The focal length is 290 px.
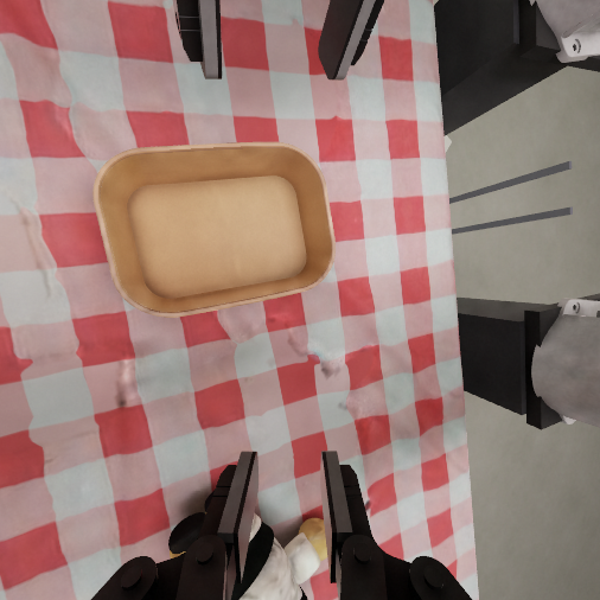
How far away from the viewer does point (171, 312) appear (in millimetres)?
201

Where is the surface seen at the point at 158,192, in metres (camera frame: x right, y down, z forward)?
(-0.116, -0.087, 0.234)

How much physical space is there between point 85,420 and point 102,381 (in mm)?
34

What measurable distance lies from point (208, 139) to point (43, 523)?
34.4cm

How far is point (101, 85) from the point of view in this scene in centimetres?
22.2

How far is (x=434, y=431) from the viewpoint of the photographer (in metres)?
0.360

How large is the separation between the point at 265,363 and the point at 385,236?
0.616 ft

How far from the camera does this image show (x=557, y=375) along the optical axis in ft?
1.227

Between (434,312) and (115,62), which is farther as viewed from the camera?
(434,312)

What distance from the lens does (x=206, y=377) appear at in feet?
0.866

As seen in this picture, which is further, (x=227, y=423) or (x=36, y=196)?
(x=227, y=423)

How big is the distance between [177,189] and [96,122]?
74 mm

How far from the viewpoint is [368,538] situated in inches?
3.50

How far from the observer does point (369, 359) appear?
1.058 feet

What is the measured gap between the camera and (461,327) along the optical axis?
0.496 m

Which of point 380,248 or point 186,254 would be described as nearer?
point 186,254

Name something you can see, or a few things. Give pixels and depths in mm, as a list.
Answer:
- brown paper box (262,208): 263 mm

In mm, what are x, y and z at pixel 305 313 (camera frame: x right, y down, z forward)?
(5, 14, 292)
